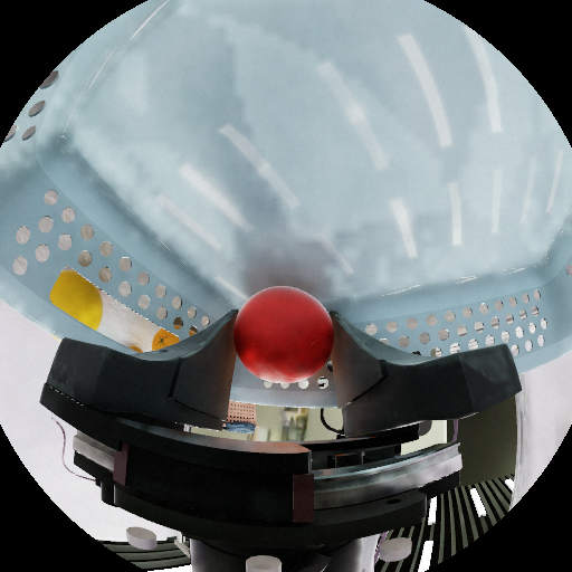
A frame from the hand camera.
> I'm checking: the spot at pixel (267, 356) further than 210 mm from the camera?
no
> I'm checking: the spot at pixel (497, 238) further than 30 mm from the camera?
yes
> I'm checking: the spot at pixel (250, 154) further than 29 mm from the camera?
yes
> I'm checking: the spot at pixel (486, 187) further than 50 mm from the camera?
yes
